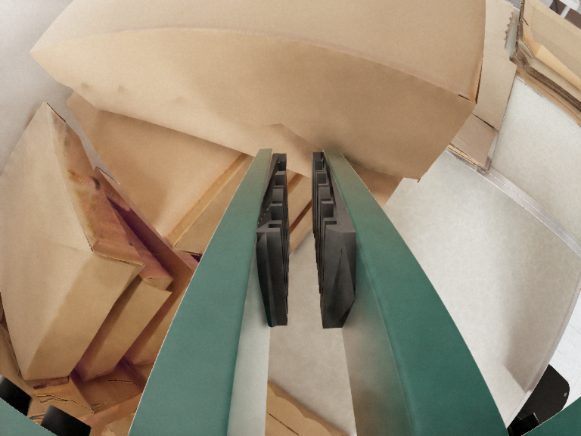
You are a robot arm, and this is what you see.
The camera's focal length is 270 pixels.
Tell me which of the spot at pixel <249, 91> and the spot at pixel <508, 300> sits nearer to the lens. The spot at pixel <249, 91>
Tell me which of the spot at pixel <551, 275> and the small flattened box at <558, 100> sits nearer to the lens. The spot at pixel <551, 275>
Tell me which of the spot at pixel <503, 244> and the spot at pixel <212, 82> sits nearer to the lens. The spot at pixel <212, 82>
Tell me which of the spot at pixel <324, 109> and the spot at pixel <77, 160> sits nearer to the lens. The spot at pixel <324, 109>
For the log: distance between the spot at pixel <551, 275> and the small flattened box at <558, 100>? 34.0 cm
